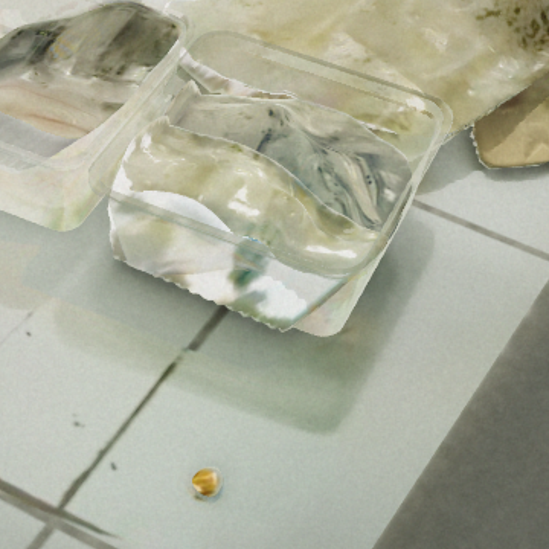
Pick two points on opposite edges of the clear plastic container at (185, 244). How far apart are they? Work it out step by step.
Real size ≈ 17.3 cm
Opposite edges: (126, 123), (399, 225)
Apparent size = √((399 − 126)² + (225 − 123)²) = 291 px
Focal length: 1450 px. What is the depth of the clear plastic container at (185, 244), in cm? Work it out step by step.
Depth = focal length × real size ÷ apparent size = 1450 × 17.3 ÷ 291 = 86.2 cm
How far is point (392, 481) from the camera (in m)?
0.758
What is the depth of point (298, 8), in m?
1.016
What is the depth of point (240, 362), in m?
0.811
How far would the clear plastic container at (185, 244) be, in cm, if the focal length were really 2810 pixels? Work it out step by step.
Depth = focal length × real size ÷ apparent size = 2810 × 17.3 ÷ 291 = 167.1 cm
